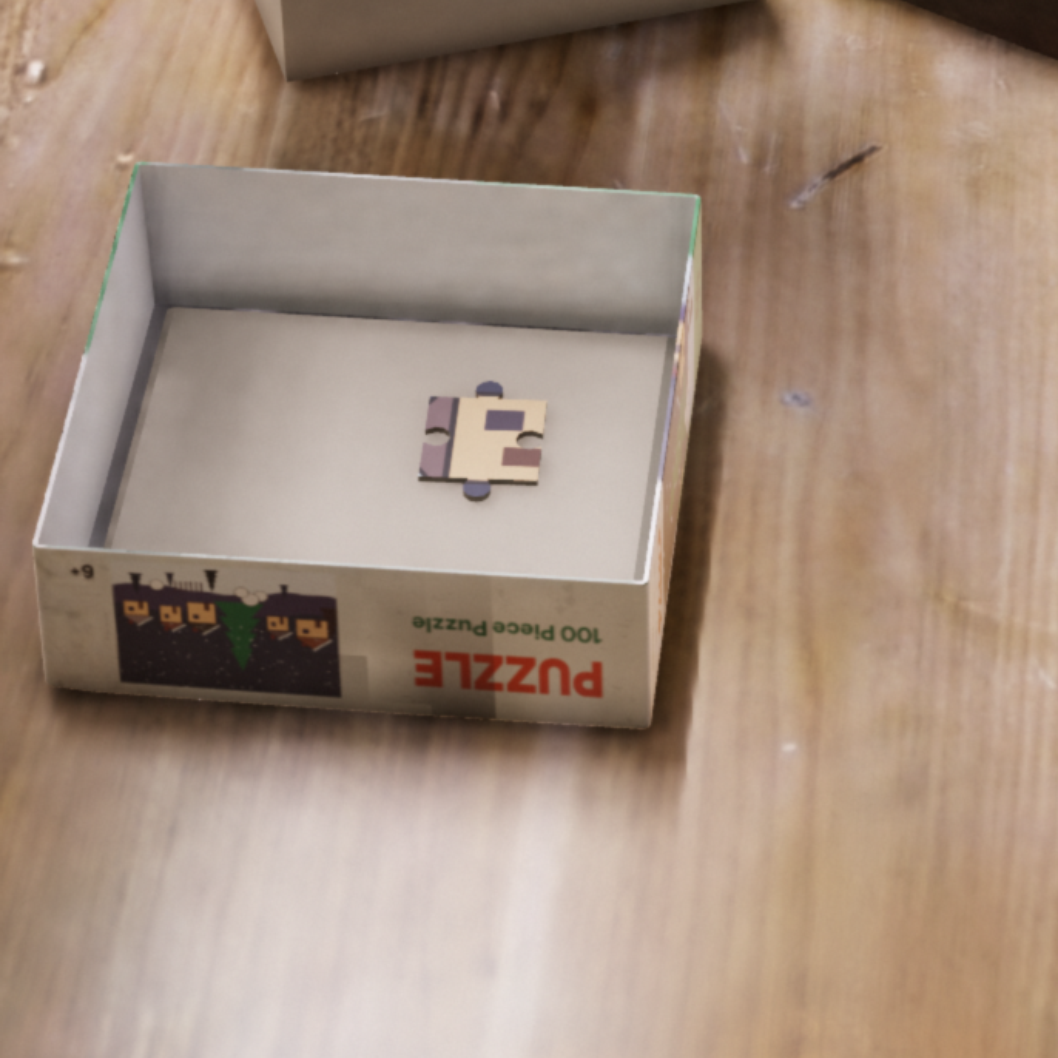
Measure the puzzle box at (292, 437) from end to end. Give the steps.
Real size ≈ 16.5 cm
Opposite edges: (64, 423), (684, 462)
Apparent size = √((684 − 64)² + (462 − 423)²) = 621 px
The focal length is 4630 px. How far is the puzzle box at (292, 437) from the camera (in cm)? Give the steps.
Distance from the camera = focal length × real size ÷ apparent size = 4630 × 16.5 ÷ 621 = 123.0 cm
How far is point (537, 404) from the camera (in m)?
1.260
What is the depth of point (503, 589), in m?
1.152
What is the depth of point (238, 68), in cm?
138.2
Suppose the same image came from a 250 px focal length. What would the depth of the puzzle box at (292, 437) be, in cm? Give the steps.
Distance from the camera = focal length × real size ÷ apparent size = 250 × 16.5 ÷ 621 = 6.6 cm
